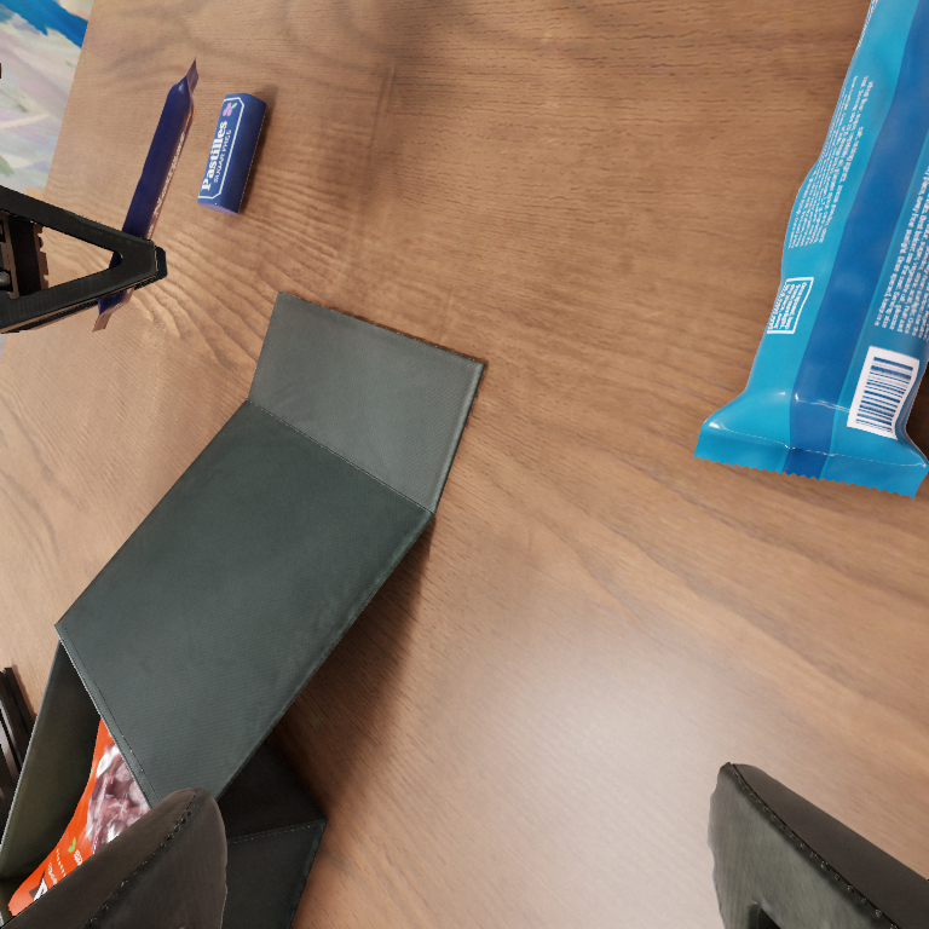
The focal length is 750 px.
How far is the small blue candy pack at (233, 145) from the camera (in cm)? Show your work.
Actual span: about 8.2 cm
Endpoints: (216, 211), (247, 93)
Apparent span = sqrt((247 - 216)^2 + (211 - 93)^2) = 122 px
Depth = focal length * actual span / apparent span = 750 * 8.2 / 122 = 50.4 cm
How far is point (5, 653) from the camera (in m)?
0.78
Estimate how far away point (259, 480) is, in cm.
43.2
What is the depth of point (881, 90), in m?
0.20
